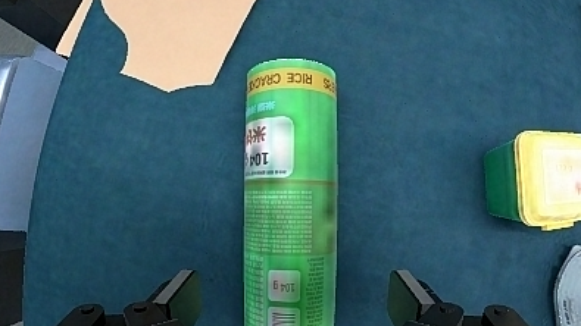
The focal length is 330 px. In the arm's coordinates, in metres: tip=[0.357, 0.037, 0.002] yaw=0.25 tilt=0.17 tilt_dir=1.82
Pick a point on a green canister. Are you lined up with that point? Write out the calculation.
Green canister: pixel (289, 248)
Spot straight below the gripper: (295, 266)
Gap right in the picture ≈ -0.003 m
Gap up in the picture ≈ 0.011 m
Picture right, in the arm's axes = (cos(yaw), sin(yaw)) = (cos(0.25), sin(0.25)) = (0.969, 0.247)
Picture up, in the arm's axes = (-sin(yaw), cos(yaw)) = (-0.247, 0.969)
Move = gap right × picture right + gap up × picture up = -0.003 × (0.969, 0.247) + 0.011 × (-0.247, 0.969) = (-0.006, 0.010) m
Target = tip + move = (0.357, 0.037) + (-0.006, 0.010) = (0.351, 0.047) m
Length of the move = √((-0.006)² + 0.010²) = 0.012 m
Lined up (within 0.02 m)? 0.012 < 0.02, so yes
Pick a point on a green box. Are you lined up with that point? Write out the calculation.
Green box: pixel (497, 171)
Spot straight below the gripper: (295, 266)
Gap right in the picture ≈ 0.167 m
Gap up in the picture ≈ 0.063 m
Picture right, in the arm's axes = (cos(yaw), sin(yaw)) = (cos(0.25), sin(0.25)) = (0.969, 0.247)
Picture up, in the arm's axes = (-sin(yaw), cos(yaw)) = (-0.247, 0.969)
Move = gap right × picture right + gap up × picture up = 0.167 × (0.969, 0.247) + 0.063 × (-0.247, 0.969) = (0.146, 0.102) m
Target = tip + move = (0.357, 0.037) + (0.146, 0.102) = (0.503, 0.139) m
Length of the move = √(0.146² + 0.102²) = 0.178 m
Lined up (within 0.02 m)? 0.178 ≥ 0.02, so no
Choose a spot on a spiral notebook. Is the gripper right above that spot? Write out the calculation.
Spiral notebook: pixel (166, 18)
Spot straight below the gripper: (295, 266)
Gap right in the picture ≈ -0.119 m
Gap up in the picture ≈ 0.213 m
Picture right, in the arm's axes = (cos(yaw), sin(yaw)) = (cos(0.25), sin(0.25)) = (0.969, 0.247)
Picture up, in the arm's axes = (-sin(yaw), cos(yaw)) = (-0.247, 0.969)
Move = gap right × picture right + gap up × picture up = -0.119 × (0.969, 0.247) + 0.213 × (-0.247, 0.969) = (-0.168, 0.177) m
Target = tip + move = (0.357, 0.037) + (-0.168, 0.177) = (0.189, 0.214) m
Length of the move = √((-0.168)² + 0.177²) = 0.244 m
Lined up (within 0.02 m)? 0.244 ≥ 0.02, so no
